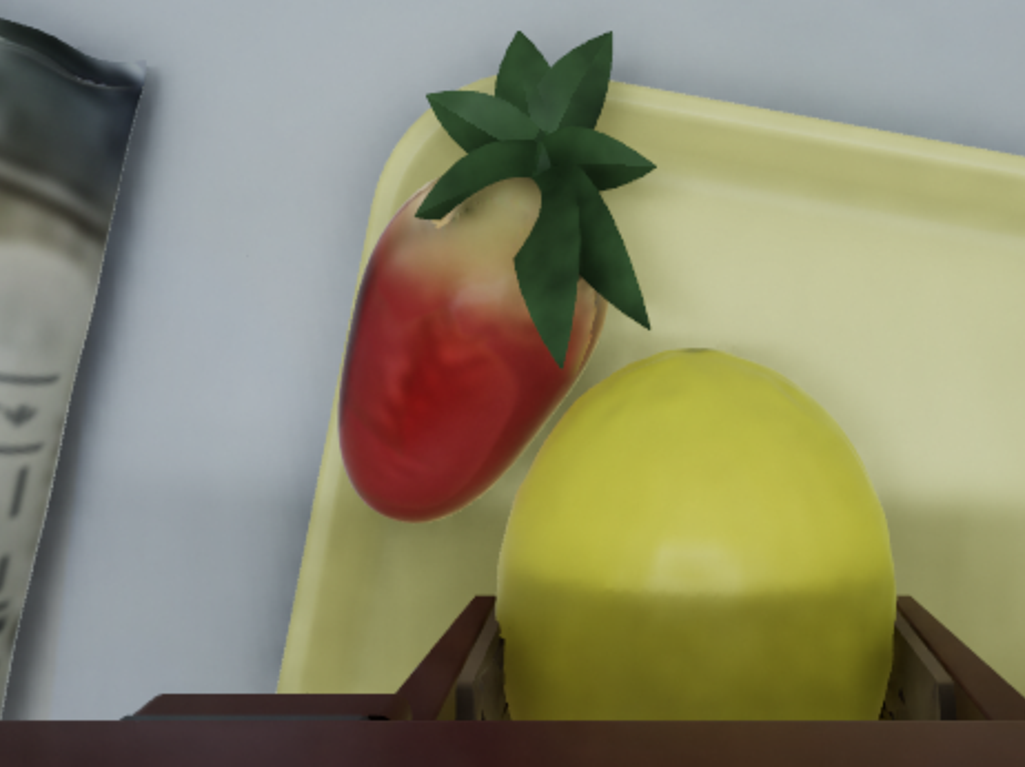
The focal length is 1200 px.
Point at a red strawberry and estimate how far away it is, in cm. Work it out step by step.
Pixel: (451, 346)
Edges: (491, 487), (503, 60)
Apparent span = √((503 − 491)² + (487 − 60)²) = 427 px
Physical span ≈ 7.3 cm
Depth = focal length × physical span / apparent span = 1200 × 7.3 / 427 = 20.5 cm
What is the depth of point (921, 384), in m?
0.231
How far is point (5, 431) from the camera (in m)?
0.210
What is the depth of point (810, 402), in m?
0.172
